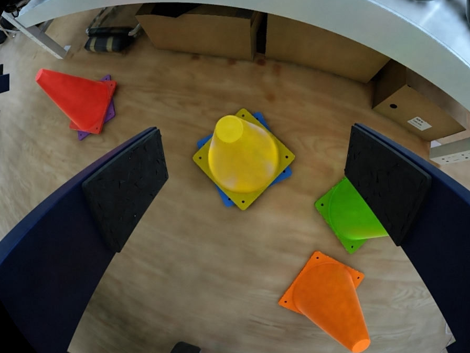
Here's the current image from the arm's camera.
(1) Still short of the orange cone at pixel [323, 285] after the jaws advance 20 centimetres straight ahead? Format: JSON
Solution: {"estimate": false}
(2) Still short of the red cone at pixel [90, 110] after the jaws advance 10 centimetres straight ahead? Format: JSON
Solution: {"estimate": true}
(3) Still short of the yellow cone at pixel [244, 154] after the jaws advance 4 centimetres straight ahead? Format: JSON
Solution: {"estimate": true}
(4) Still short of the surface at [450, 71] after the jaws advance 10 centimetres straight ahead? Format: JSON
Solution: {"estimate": false}
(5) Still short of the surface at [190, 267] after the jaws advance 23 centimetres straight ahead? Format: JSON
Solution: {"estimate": false}
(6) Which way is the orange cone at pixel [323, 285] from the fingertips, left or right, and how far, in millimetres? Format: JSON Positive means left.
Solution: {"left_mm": -105}
